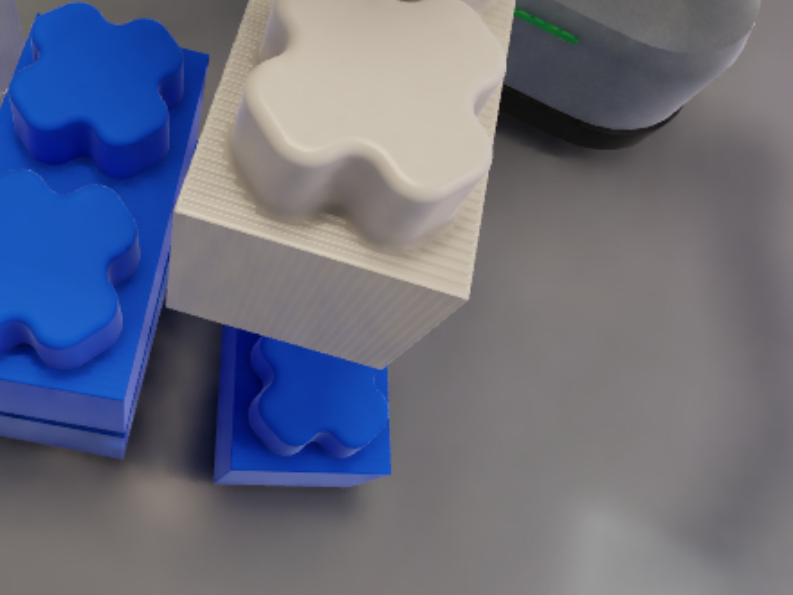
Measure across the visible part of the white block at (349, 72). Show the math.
Real size: about 15.0 cm
Endpoints: (232, 48), (499, 103)
Apparent size = sqrt((499 - 232)^2 + (103 - 48)^2) = 273 px
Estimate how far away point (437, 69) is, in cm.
34.9
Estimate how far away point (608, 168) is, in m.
1.080
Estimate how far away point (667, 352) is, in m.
0.978
